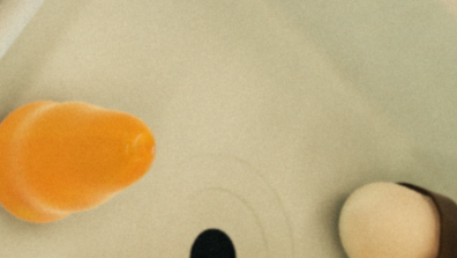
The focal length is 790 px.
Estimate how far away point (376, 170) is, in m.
0.28
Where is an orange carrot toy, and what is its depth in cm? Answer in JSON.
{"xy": [59, 140], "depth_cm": 18.3}
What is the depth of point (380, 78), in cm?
27.2
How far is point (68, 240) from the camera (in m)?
0.22
